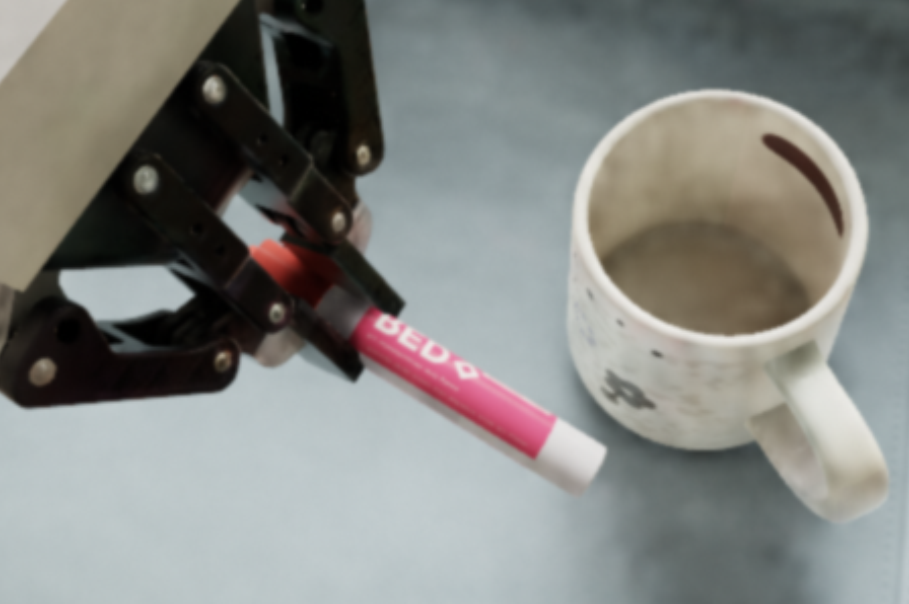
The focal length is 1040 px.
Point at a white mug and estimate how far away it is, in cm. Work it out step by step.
Location: (690, 327)
Opposite edges: (702, 91), (731, 447)
Size in the image = sqrt((731 - 702)**2 + (447 - 91)**2) = 357 px
Real size ~ 12.7 cm
Depth = focal length * real size / size in the image = 1040 * 12.7 / 357 = 37.0 cm
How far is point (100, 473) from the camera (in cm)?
40.0
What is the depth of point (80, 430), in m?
0.406
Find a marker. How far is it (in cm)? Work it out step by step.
Location: (546, 442)
Opposite edges: (318, 305), (596, 476)
Size in the image = sqrt((596 - 318)**2 + (476 - 305)**2) = 326 px
Real size ~ 9.1 cm
Depth = focal length * real size / size in the image = 1040 * 9.1 / 326 = 29.0 cm
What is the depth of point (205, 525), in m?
0.393
